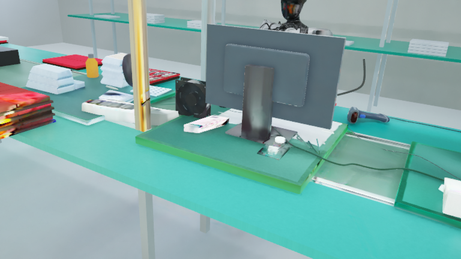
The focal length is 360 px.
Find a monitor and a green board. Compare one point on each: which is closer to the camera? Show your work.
Monitor: pixel (269, 83), depth ≈ 115.6 cm
Green board: pixel (421, 186), depth ≈ 100.4 cm
Comparison: 100.4 < 115.6
Answer: green board
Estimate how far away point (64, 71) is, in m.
1.68
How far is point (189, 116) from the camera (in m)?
1.44
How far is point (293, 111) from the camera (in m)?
1.19
